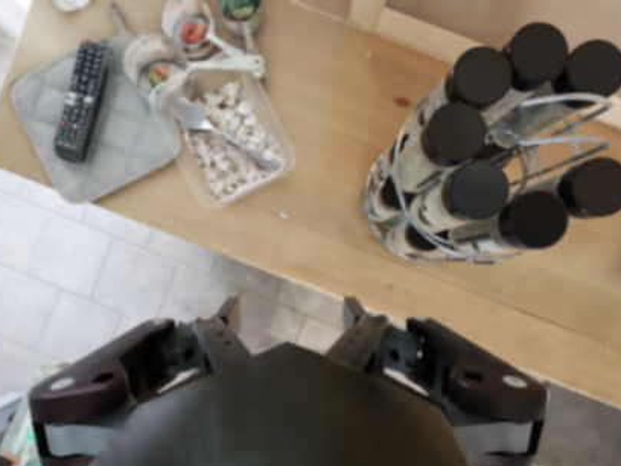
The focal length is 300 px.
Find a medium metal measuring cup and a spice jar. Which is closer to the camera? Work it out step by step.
Medium metal measuring cup: pixel (174, 11), depth ≈ 43.3 cm
Spice jar: pixel (428, 209), depth ≈ 26.0 cm
Depths: 26.0 < 43.3
Closer to the camera: spice jar
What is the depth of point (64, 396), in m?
0.078
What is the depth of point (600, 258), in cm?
45.3
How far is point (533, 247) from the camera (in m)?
0.220
